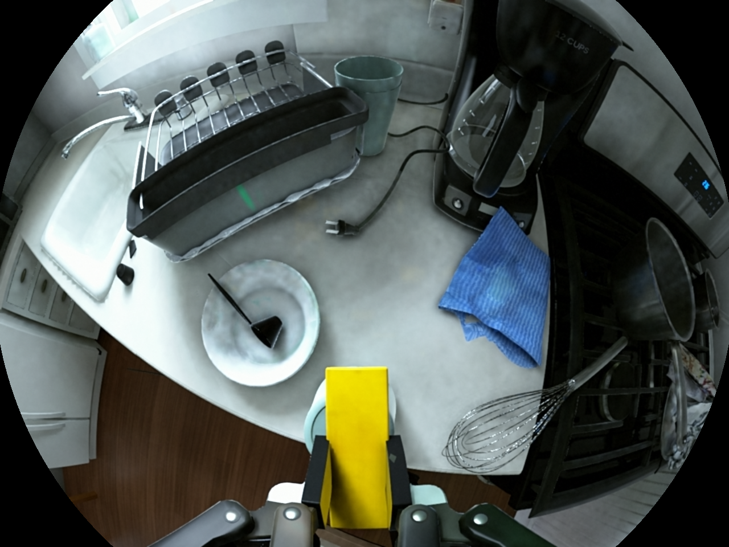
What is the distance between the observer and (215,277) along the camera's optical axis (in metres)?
0.306

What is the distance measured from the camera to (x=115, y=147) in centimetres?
48.4

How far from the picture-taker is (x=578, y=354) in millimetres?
233

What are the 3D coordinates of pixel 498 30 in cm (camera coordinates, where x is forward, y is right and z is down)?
(15.1, 13.7, -25.0)

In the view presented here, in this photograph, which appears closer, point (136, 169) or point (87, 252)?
point (136, 169)

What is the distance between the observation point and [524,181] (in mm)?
322

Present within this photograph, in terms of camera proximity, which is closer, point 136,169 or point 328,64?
point 136,169

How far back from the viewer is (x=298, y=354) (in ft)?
0.827

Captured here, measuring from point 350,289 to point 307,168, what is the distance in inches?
5.92

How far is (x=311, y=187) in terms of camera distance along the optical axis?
0.307 metres

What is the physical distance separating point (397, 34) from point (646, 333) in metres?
0.650

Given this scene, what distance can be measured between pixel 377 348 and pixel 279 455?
1108mm

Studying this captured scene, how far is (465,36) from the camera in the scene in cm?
19.6

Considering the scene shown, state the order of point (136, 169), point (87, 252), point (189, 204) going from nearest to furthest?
point (189, 204) < point (136, 169) < point (87, 252)

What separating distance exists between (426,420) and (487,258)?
0.702 feet

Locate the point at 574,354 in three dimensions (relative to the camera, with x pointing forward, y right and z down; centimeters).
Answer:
(23.7, 26.7, 10.3)

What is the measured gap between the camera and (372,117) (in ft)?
0.970
